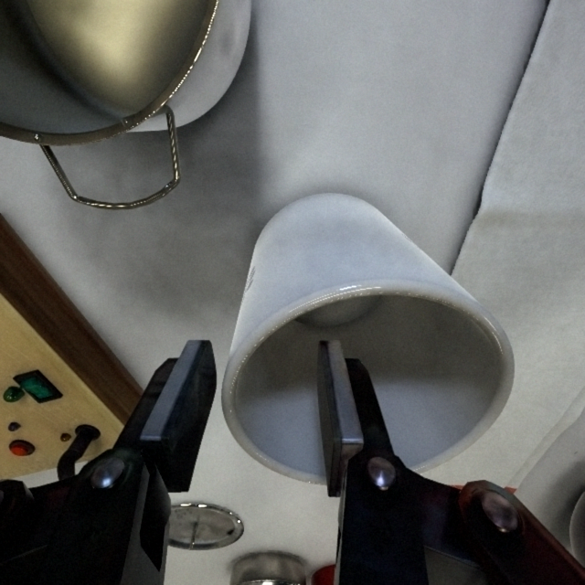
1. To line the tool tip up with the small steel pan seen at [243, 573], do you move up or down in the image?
Down in the wrist-cam view.
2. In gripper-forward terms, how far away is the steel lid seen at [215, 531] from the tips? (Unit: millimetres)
I'd say 72 mm.
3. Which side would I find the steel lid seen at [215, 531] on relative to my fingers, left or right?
Left.
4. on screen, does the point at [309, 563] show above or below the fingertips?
The point at [309, 563] appears below the fingertips in the shot.
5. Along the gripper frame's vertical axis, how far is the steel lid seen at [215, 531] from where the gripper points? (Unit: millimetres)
For the arm to point straight at the steel lid seen at [215, 531], its up/down shift in the gripper's frame is 303 mm down.
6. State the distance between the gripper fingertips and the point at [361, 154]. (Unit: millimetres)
Roughly 105 mm.
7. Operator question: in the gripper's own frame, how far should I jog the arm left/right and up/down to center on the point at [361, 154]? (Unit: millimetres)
Aligning the claw with the point at [361, 154] in the end effector's frame takes 41 mm to the right and 57 mm up.
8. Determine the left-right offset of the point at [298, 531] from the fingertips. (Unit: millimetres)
15 mm to the right, more or less.
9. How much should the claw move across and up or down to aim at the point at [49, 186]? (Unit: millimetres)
Move 108 mm to the left and 43 mm up to align with the point at [49, 186].
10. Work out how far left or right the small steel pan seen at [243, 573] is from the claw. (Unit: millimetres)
I'd say 46 mm to the left.
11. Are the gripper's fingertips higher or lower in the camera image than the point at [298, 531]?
The gripper's fingertips are higher in the camera image.
